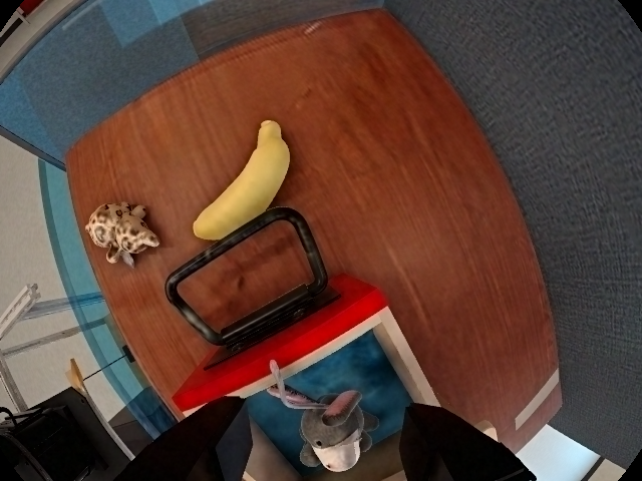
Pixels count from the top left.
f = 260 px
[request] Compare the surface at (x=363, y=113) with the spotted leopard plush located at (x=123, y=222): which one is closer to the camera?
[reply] spotted leopard plush located at (x=123, y=222)
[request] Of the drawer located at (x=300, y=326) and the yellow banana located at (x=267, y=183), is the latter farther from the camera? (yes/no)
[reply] Yes.
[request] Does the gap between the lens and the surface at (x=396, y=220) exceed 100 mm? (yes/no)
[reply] Yes.
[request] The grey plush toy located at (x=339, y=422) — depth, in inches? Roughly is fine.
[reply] 3
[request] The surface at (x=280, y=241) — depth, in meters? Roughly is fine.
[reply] 0.19
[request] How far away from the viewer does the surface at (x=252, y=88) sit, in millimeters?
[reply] 197
